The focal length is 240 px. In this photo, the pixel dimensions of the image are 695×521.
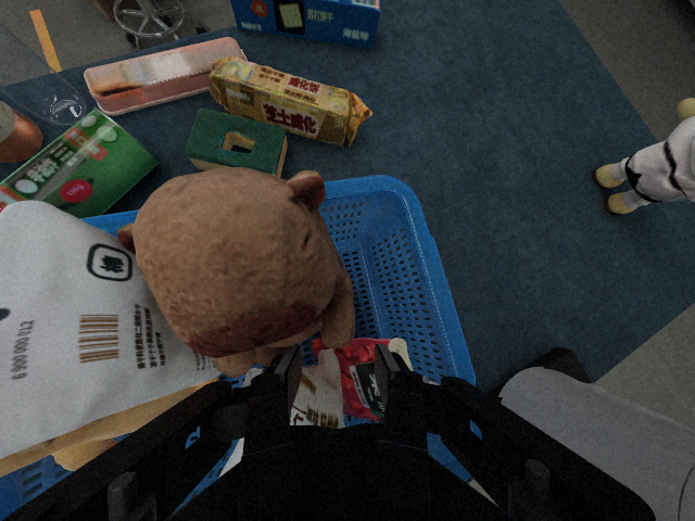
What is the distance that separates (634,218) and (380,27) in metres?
0.525

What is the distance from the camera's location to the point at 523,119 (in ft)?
1.297

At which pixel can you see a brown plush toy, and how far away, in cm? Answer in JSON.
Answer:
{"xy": [227, 264], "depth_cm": 9.9}

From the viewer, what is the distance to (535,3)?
45.0cm

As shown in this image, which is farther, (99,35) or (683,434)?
(99,35)

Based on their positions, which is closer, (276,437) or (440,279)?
(276,437)

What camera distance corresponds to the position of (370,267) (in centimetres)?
30.7

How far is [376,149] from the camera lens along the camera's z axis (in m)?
0.349

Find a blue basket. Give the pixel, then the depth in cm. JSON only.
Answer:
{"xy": [376, 195], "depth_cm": 22.6}

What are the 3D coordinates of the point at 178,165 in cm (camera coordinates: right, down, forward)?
(-21.9, -12.3, 30.6)

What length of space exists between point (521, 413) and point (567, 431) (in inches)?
1.68

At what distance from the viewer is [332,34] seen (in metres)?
0.358

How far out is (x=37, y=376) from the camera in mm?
102

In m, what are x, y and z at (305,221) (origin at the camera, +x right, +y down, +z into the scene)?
(-0.025, -0.023, 0.139)

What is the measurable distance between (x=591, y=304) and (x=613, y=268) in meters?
0.075

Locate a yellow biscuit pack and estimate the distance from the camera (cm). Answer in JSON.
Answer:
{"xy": [232, 87], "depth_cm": 27.8}

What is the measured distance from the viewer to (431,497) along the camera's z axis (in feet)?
0.174

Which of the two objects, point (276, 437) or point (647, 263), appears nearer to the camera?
point (276, 437)

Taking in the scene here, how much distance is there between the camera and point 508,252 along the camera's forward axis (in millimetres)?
347

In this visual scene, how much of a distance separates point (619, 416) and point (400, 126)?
408 millimetres

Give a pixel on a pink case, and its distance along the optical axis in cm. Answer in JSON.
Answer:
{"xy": [137, 81], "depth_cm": 29.4}
